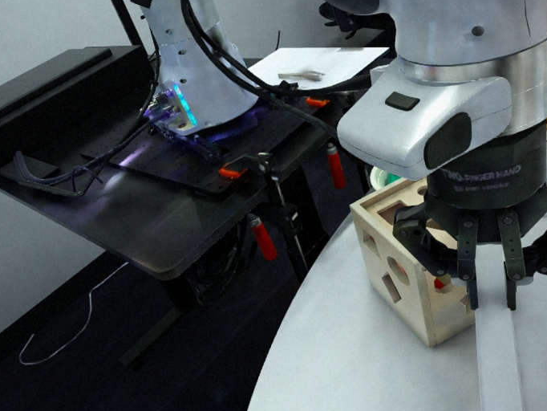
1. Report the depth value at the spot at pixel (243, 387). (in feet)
~5.0 feet
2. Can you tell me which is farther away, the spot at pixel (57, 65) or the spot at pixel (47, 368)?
the spot at pixel (47, 368)
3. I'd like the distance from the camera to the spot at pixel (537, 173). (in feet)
~1.0 feet
